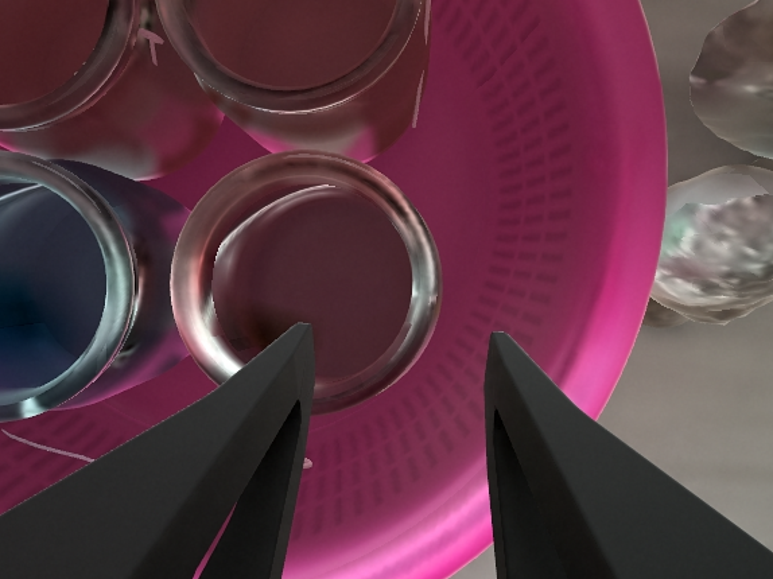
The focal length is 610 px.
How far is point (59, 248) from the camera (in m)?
0.258
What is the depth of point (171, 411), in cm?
26.7
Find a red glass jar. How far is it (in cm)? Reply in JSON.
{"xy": [226, 296], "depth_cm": 22.2}
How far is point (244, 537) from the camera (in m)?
0.096
